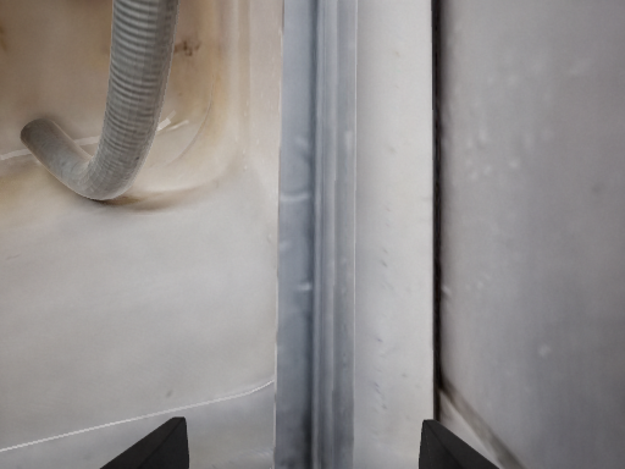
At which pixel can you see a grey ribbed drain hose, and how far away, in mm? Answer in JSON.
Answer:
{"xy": [136, 116], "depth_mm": 221}

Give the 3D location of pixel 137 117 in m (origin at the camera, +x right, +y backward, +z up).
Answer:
(-0.081, -0.221, 0.054)

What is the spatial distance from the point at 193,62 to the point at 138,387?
28.2 cm

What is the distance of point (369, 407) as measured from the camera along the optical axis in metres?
0.16

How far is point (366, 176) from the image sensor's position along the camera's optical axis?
0.14m

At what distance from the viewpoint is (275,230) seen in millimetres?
215

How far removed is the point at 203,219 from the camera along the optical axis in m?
0.28

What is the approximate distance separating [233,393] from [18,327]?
0.11m

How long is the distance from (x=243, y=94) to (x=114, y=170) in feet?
0.26

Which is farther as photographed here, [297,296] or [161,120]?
[161,120]

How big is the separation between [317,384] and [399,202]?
63 mm

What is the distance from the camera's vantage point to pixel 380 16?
0.13 meters

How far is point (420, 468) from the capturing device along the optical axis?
0.11 metres

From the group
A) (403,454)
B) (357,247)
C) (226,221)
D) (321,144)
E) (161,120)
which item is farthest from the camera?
(161,120)

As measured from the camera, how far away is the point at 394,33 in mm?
129

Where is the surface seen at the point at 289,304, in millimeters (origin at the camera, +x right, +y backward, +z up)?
(-5, -104, -15)

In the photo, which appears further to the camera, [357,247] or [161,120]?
[161,120]

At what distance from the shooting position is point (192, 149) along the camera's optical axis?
1.221ft
